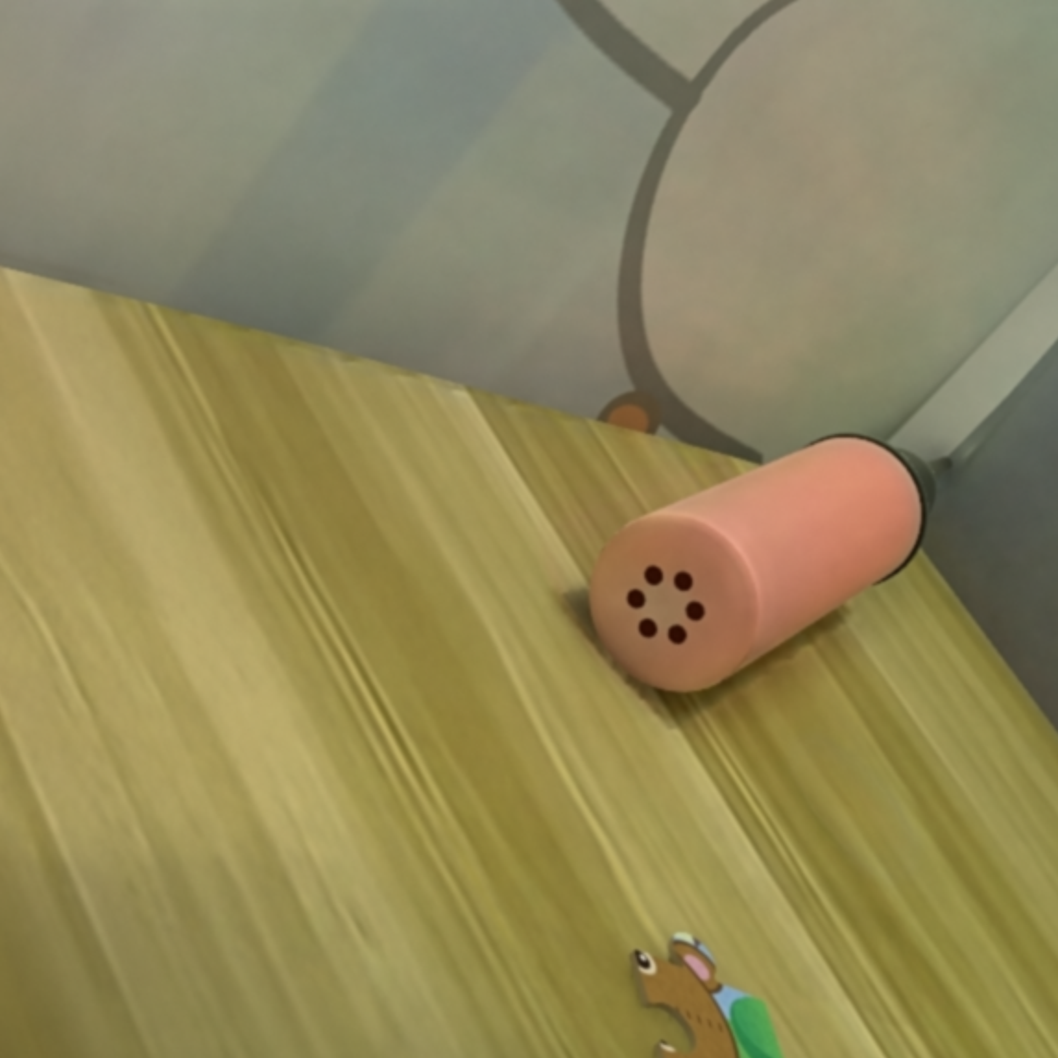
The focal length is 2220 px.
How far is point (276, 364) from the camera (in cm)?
59.6
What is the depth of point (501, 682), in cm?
55.3
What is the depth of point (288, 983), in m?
0.421
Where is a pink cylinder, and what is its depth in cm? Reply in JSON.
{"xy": [730, 604], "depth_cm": 57.9}
